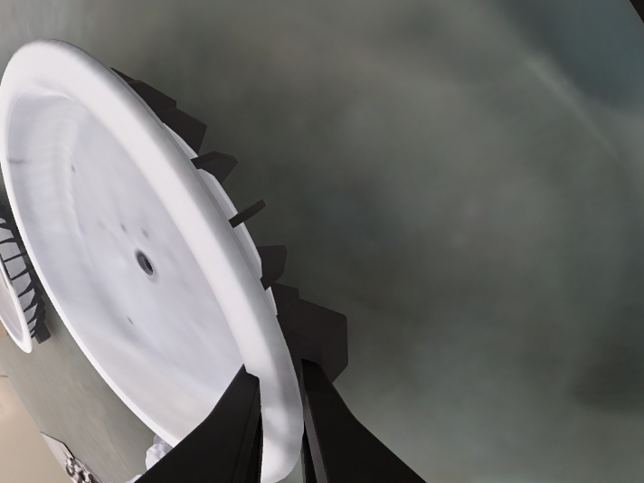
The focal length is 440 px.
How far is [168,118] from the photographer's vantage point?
0.092 metres

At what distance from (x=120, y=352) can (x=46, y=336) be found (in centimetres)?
21.8

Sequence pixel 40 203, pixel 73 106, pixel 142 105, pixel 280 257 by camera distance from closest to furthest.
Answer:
pixel 142 105 < pixel 280 257 < pixel 73 106 < pixel 40 203

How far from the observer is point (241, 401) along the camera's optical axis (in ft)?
0.260

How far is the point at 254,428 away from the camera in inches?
3.22

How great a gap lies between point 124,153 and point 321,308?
0.247ft

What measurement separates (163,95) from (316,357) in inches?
3.02

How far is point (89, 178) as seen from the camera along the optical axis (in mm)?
145

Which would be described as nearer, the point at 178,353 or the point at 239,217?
the point at 239,217

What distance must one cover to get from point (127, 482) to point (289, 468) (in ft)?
0.608

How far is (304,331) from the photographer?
0.100 m

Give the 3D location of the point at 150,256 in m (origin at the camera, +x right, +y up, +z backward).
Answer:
(-0.058, -0.005, -0.141)

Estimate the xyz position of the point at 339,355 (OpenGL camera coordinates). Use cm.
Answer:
(0.5, -2.8, -10.6)

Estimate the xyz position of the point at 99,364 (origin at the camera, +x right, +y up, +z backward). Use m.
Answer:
(-0.103, -0.058, -0.181)

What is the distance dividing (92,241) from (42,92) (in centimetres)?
8.3

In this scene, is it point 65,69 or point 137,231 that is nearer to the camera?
point 65,69

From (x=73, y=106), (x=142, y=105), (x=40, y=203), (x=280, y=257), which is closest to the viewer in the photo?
(x=142, y=105)

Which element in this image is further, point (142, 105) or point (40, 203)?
point (40, 203)

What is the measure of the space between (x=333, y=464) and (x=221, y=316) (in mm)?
78

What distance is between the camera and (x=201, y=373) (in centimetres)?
16.0

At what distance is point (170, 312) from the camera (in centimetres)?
15.1

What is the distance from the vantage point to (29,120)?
124mm

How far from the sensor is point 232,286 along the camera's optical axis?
0.080 metres
